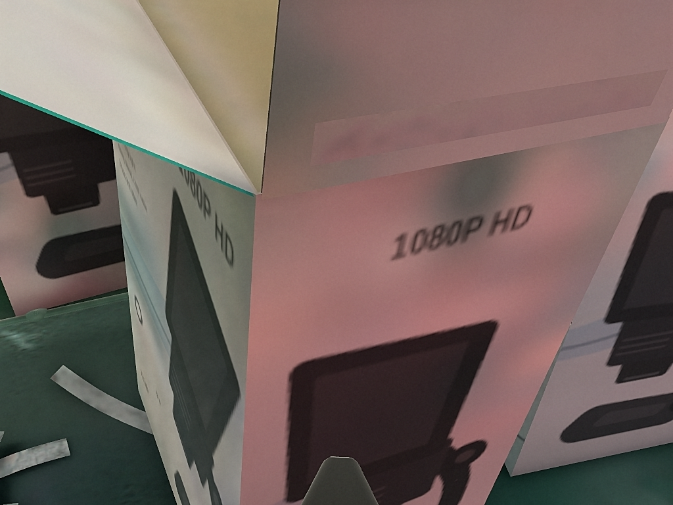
The camera is separated from the loose strip near x=63, y=376 by 38.8 centimeters.
Measured from the camera, the closer of the backing strip near x=18, y=461 and the surface at x=539, y=62 is the surface at x=539, y=62.
The straight-line distance between the backing strip near x=18, y=461 and the loose strip near x=63, y=376 is 4.9 centimeters.
Measured point to point, the surface at x=609, y=57 and the surface at x=614, y=223 are 6.0 centimeters apart.
The surface at x=157, y=383 lies at roughly 31.1 centimeters from the camera.
